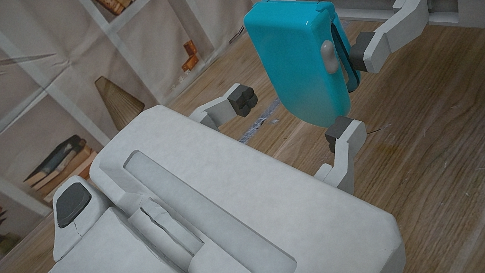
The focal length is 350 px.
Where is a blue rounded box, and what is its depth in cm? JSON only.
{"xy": [293, 40], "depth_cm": 18.7}
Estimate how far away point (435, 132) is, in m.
0.476
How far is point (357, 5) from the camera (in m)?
0.243
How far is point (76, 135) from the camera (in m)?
0.669
